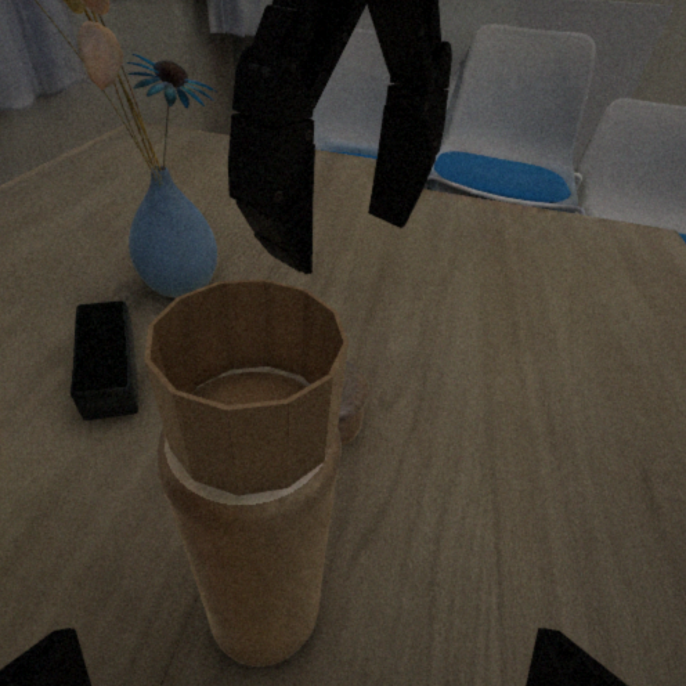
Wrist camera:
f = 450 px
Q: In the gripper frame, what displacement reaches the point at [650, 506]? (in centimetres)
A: 24.3 centimetres right, then 12.5 centimetres down, then 18.8 centimetres forward
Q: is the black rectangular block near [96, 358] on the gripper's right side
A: No
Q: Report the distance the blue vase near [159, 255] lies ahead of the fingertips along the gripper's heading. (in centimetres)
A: About 33.9 centimetres
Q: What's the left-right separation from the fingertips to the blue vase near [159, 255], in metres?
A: 0.162 metres left
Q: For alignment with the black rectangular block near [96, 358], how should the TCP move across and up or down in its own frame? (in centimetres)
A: 18.8 centimetres left, then 2.8 centimetres down
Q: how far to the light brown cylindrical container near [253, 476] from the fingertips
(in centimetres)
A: About 3.5 centimetres
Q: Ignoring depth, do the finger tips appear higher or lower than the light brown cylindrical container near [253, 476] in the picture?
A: Lower
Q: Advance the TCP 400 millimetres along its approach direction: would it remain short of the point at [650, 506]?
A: No
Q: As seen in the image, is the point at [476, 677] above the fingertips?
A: No
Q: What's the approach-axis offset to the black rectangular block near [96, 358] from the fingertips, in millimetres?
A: About 246 millimetres
